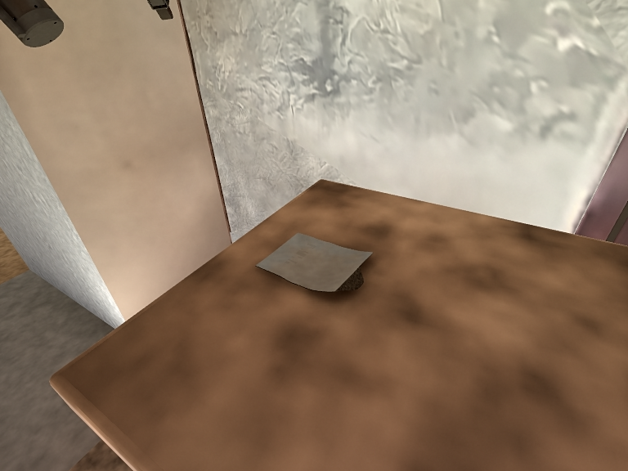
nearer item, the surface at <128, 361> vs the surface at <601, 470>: The surface at <601, 470>.
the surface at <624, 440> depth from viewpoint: 131 mm.
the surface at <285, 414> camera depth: 145 mm.
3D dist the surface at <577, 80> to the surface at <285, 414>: 430 mm.
